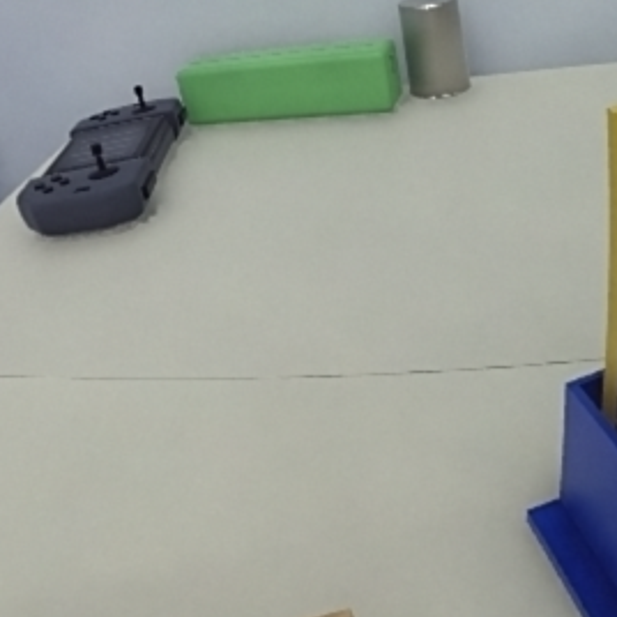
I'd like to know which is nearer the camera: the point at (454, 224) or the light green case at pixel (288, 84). the point at (454, 224)
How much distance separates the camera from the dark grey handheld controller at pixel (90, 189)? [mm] 487 mm
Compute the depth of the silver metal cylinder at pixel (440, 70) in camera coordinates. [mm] 587 mm
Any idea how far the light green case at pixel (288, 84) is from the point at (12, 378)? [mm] 350 mm
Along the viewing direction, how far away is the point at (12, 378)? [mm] 367 mm
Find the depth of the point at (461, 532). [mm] 245 mm
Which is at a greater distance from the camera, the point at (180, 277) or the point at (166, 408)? the point at (180, 277)
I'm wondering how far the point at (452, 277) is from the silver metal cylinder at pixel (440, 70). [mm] 276 mm
